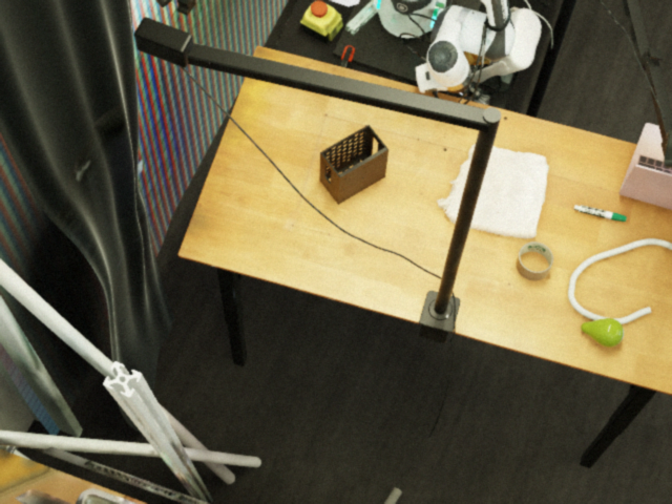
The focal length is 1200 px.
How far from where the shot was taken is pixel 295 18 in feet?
10.359

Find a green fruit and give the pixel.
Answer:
(606, 335)

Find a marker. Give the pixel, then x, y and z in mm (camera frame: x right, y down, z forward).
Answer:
(606, 214), at (629, -87, 2788)

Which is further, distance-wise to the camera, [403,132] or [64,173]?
[403,132]

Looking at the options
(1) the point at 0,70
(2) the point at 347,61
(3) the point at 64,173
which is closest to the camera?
(1) the point at 0,70

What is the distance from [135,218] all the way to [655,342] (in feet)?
3.939

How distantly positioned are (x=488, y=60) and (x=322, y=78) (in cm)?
100.3

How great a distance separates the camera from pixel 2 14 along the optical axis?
5.983 ft

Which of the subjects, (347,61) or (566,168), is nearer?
(566,168)

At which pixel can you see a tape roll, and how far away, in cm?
(532,245), 272.9 cm

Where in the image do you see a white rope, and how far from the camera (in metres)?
(633, 244), 2.762 metres

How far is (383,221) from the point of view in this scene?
9.142 feet

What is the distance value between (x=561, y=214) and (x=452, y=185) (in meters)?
0.264

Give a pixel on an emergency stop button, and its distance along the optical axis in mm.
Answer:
(329, 19), 3073 mm

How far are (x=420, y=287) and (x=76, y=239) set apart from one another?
0.785 metres

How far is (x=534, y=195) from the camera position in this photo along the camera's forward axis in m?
2.803

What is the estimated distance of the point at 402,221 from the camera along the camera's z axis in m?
2.788

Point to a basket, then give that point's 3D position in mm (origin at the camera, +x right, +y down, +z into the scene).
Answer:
(353,181), at (40, -162, 2737)

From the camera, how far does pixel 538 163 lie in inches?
111.56

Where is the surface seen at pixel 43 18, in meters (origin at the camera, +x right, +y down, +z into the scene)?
(-0.481, -0.384, 1.973)

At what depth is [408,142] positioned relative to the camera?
9.429 ft

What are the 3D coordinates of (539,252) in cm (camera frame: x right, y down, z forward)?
(46.7, 0.1, 275.9)

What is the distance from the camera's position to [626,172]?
285.5cm
